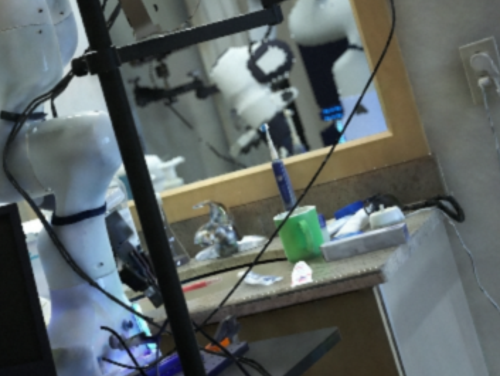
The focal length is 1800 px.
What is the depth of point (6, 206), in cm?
233.5
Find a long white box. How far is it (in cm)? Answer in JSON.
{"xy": [343, 244], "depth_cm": 306.8}
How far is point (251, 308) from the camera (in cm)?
301.1
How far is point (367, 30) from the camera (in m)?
3.378
